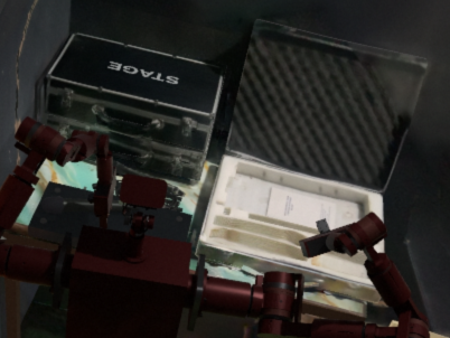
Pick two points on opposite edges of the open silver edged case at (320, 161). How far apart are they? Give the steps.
True span ≈ 59.7 cm
Edge pixels: (227, 140), (390, 178)
Span in the image = √((390 - 227)² + (178 - 140)²) = 167 px
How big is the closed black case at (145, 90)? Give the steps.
True span ≈ 58.7 cm
Edge pixels: (49, 68), (217, 107)
Span in the image = √((217 - 49)² + (107 - 68)²) = 172 px
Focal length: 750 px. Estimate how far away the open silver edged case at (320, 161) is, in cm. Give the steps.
Distance = focal length × true span / span in the image = 750 × 59.7 / 167 = 268.1 cm
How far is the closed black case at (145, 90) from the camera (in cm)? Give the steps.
Distance = focal length × true span / span in the image = 750 × 58.7 / 172 = 256.0 cm
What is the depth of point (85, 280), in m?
1.814
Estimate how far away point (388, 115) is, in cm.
257.4
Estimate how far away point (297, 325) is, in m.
1.858
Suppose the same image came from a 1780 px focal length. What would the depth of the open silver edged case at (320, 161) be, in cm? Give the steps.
Distance = focal length × true span / span in the image = 1780 × 59.7 / 167 = 636.3 cm
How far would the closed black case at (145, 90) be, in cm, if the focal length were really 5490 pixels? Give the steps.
Distance = focal length × true span / span in the image = 5490 × 58.7 / 172 = 1873.6 cm
